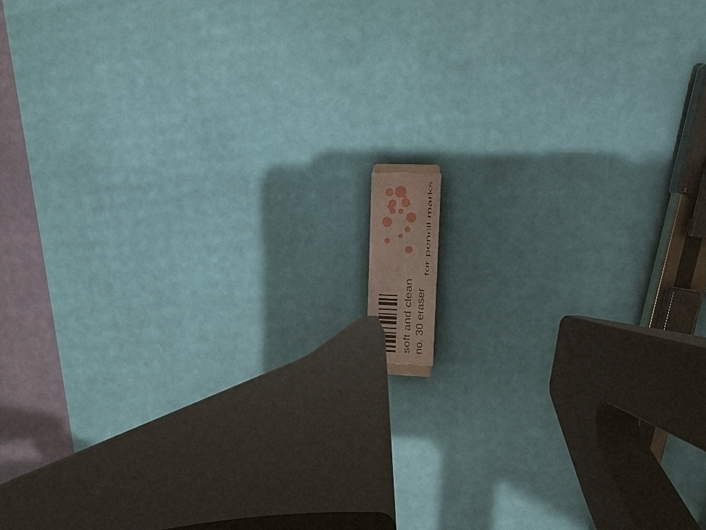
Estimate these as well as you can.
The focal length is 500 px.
how much left or right till im lined up with the small white patterned eraser at (398, 205)
Answer:
Maybe 0.7 cm to the left.
Could you estimate how far the spot at (434, 295) is from the fingertips of the gripper?
Answer:
3.9 cm, roughly.
Which way and how far, on each of its three axes, should the hand travel to reach the spot at (72, 368)?
Answer:
Head 9.9 cm to the left, 3.8 cm down and 5.3 cm forward.
sideways move needed to align with the spot at (139, 63)?
Answer:
7.4 cm to the left, approximately.
